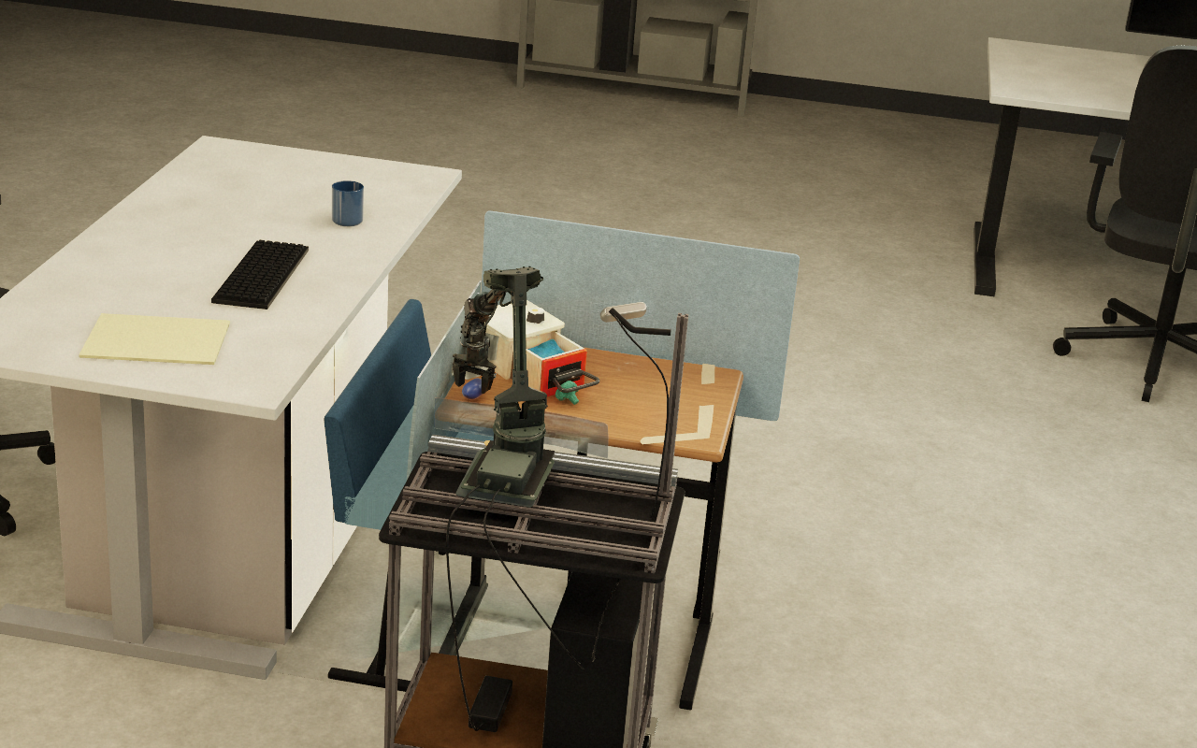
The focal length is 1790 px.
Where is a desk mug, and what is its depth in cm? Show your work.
Pixel: (347, 214)
Opposite edges: (347, 180), (347, 226)
Size in the image = 226 - 180 = 46 px
True size ≈ 12.1 cm
Depth = focal length · true size / size in the image = 1790 · 12.1 / 46 = 470.8 cm
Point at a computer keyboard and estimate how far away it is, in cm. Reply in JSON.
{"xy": [260, 293], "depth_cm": 405.9}
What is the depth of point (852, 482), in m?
4.99
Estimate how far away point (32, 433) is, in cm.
470.2
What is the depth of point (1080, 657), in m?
4.29
